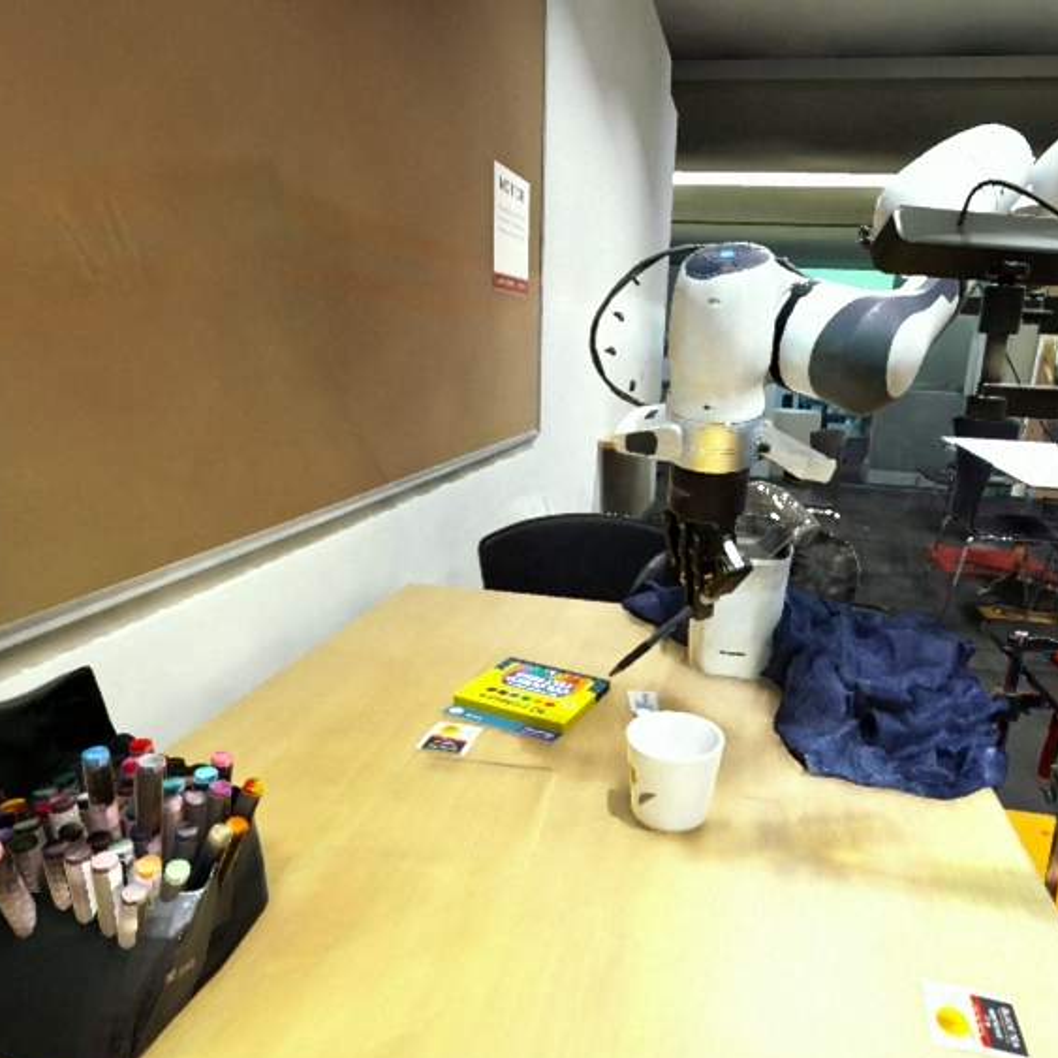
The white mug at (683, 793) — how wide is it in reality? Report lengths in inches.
3.3
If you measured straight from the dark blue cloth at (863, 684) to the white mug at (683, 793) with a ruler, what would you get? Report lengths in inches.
11.1
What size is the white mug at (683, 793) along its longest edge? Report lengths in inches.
4.7
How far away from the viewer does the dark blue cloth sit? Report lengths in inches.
34.6
